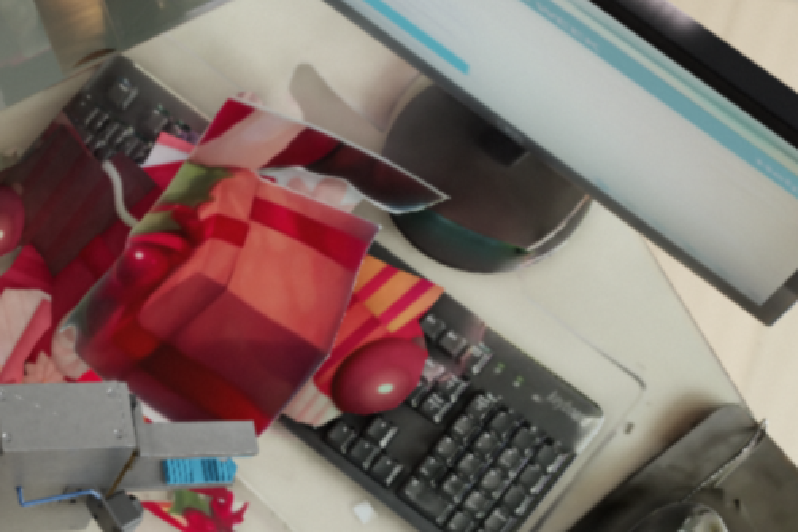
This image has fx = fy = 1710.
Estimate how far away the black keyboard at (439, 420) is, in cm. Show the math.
True size: about 14.9 cm
Opposite edges: (379, 500), (504, 336)
Apparent size = sqrt((504 - 379)^2 + (500 - 336)^2) = 206 px
Depth = focal length * true size / apparent size = 1710 * 14.9 / 206 = 123.7 cm
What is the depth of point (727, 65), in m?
0.908
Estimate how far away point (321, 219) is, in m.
1.213
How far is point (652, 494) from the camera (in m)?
1.200
